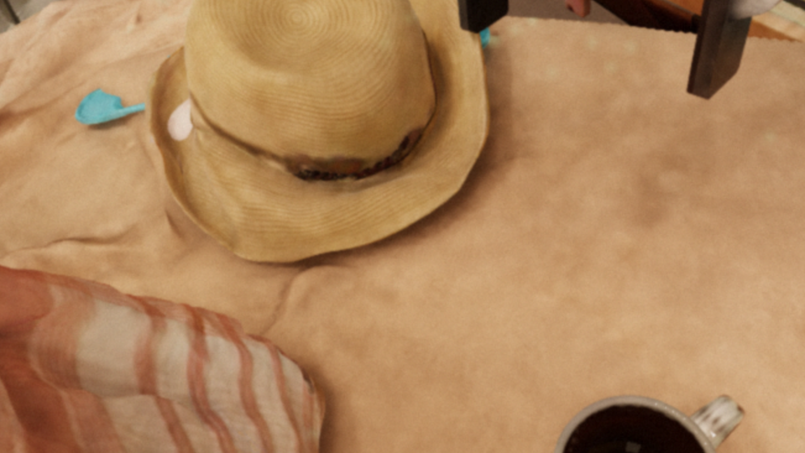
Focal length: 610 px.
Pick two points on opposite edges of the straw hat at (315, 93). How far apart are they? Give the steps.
Actual size ≈ 30.6 cm
Opposite edges: (149, 131), (483, 55)
Apparent size = √((483 − 149)² + (131 − 55)²) = 343 px
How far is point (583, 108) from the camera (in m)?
0.506
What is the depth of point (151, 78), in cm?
54.2
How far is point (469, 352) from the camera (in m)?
0.420
